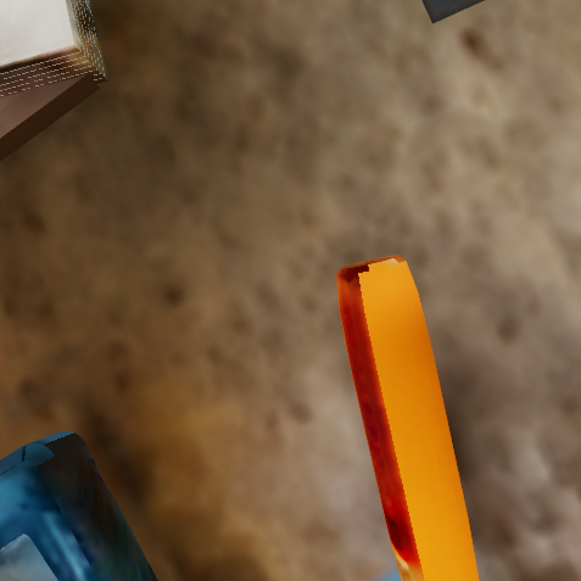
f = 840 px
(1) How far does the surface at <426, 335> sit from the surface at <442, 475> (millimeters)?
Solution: ~48 mm
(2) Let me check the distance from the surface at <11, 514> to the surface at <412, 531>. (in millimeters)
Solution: ~137 mm
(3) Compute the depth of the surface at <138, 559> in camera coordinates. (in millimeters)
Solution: ~310 mm
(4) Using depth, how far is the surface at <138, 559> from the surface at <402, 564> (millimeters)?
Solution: ~96 mm
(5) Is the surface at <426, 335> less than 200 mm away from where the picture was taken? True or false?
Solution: false
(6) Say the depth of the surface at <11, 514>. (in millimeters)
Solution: ~280 mm
